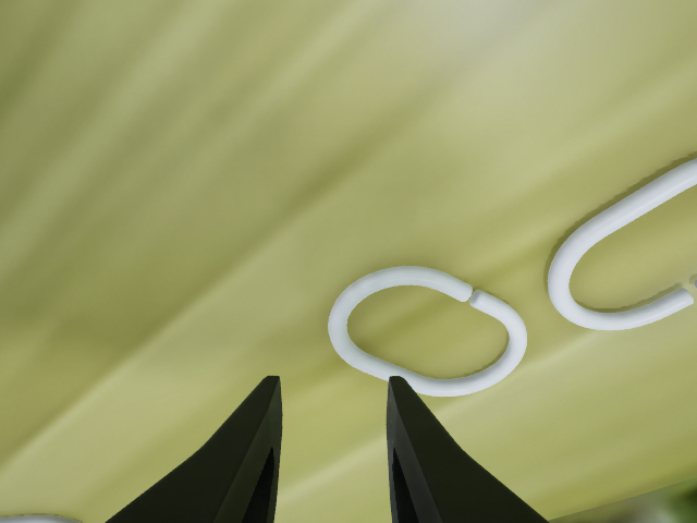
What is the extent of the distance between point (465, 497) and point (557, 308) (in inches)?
2.95

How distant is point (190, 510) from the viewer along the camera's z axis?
62 mm

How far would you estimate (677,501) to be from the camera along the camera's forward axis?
0.612 ft

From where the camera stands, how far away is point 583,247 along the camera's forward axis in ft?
0.376

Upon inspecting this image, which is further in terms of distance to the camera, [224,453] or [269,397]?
[269,397]

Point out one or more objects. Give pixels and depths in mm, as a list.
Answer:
- white plastic ring [340,315]: 128 mm

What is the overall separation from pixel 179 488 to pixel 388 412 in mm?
54

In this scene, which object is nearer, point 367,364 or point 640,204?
point 640,204

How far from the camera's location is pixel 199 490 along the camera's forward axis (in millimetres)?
66

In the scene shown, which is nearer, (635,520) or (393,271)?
(393,271)

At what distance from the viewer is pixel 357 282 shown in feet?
0.406

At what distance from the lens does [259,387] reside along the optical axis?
0.336ft

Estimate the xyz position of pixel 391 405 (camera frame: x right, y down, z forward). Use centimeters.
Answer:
(0.9, 2.9, 10.4)

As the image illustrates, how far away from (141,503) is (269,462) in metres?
0.040

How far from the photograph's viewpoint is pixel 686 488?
7.37 inches

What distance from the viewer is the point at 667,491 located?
0.190m

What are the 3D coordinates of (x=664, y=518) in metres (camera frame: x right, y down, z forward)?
(0.114, 0.093, 0.186)
